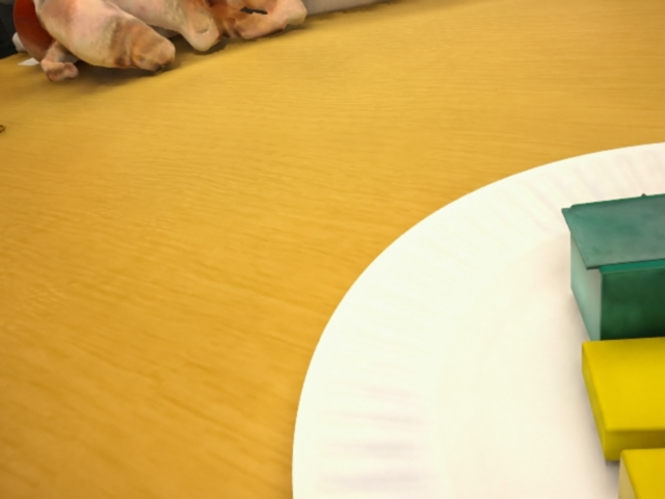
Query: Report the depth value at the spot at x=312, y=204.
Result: 27.0 centimetres.
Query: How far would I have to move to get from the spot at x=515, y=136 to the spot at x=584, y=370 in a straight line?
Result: 16.0 centimetres.
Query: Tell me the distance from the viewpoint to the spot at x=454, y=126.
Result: 31.1 centimetres.
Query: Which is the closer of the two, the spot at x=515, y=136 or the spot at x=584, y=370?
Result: The spot at x=584, y=370.
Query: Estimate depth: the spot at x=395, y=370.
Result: 15.7 centimetres.
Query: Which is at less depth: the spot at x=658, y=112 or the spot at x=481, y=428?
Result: The spot at x=481, y=428.
